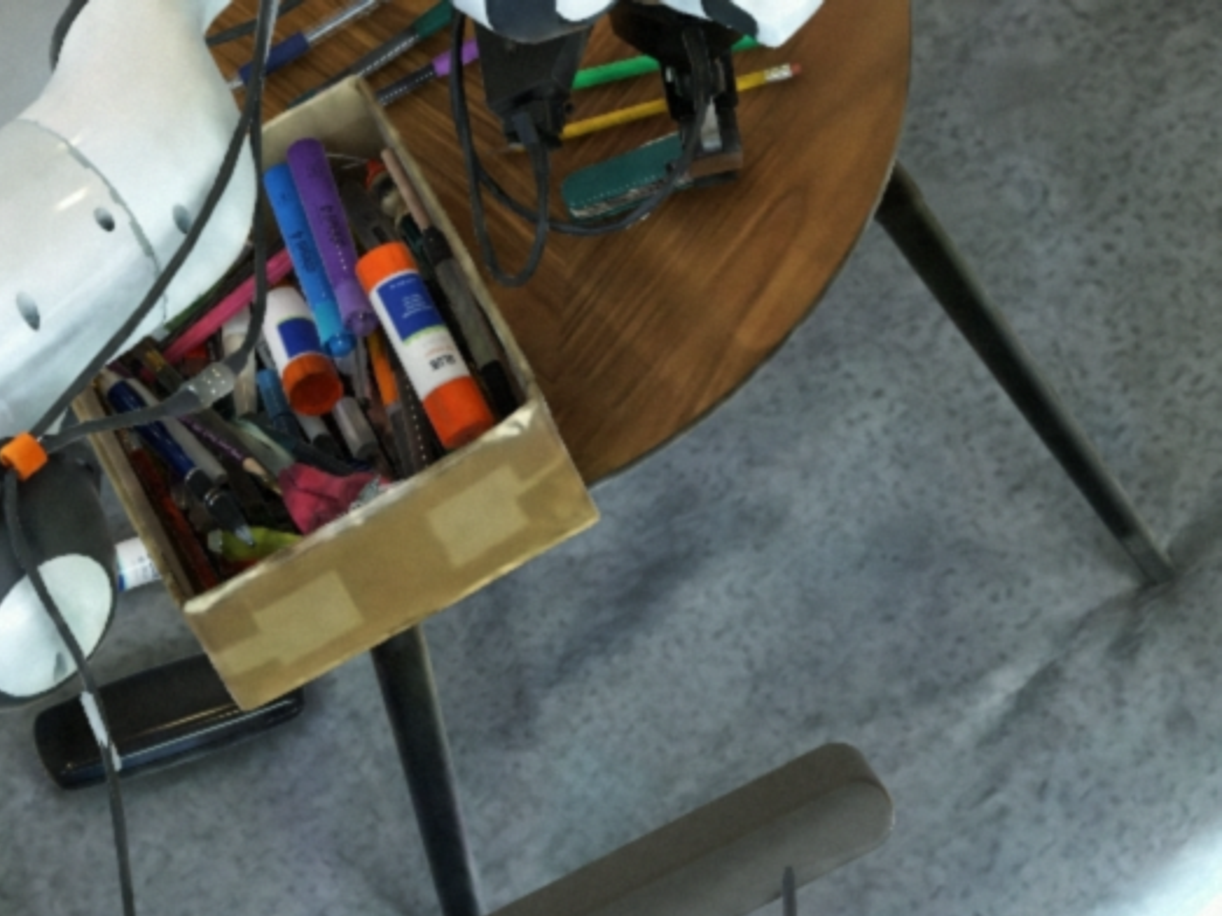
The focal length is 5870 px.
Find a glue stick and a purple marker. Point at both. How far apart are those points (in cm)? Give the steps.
Glue stick: pixel (417, 342), depth ~ 281.5 cm
Purple marker: pixel (302, 162), depth ~ 289.6 cm
Difference across the image ~ 10.7 cm
Depth difference = 289.6 - 281.5 = 8.1 cm
Total distance = sqrt(difference across the image**2 + depth difference**2) = sqrt(10.7**2 + 8.1**2) = 13.4 cm
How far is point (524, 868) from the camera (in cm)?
332.7
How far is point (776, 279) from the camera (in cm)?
288.6
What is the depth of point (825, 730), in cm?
331.6
